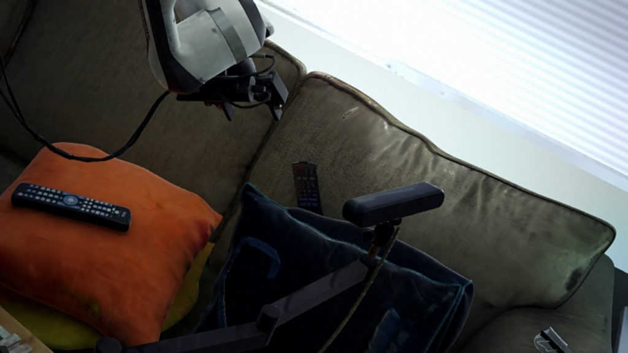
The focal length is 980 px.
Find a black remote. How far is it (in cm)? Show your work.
Location: (109, 213)
Edge pixels: (12, 192), (131, 220)
Size in the image = sqrt((131 - 12)^2 + (220 - 192)^2) = 122 px
Actual size ≈ 21.4 cm
Distance from the camera = focal length * actual size / size in the image = 980 * 21.4 / 122 = 171.9 cm
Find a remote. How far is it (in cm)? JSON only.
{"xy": [303, 177], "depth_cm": 192.0}
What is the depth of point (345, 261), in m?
1.722
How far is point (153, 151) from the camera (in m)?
2.043
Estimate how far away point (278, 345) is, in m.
1.654
